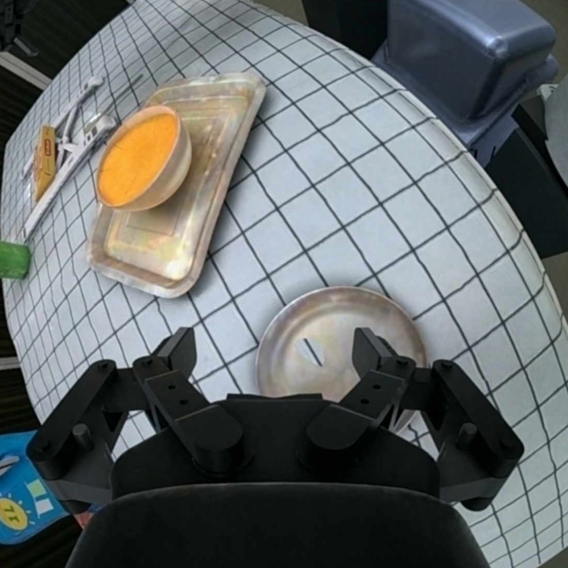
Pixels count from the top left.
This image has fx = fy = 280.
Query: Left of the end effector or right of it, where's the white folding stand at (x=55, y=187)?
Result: Easy: left.
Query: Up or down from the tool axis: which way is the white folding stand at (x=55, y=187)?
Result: The gripper should go up.
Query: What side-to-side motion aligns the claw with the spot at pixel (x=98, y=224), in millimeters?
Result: I'd say 217mm to the left.
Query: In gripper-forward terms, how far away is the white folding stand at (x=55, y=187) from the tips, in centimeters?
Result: Something like 23.2cm.
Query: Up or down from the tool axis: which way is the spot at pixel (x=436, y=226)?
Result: Move up.
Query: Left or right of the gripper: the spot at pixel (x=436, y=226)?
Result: I'd say right.
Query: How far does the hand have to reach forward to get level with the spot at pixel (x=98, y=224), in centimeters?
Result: Still 16.7cm.
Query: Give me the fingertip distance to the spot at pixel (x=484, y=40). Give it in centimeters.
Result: roughly 39.7cm
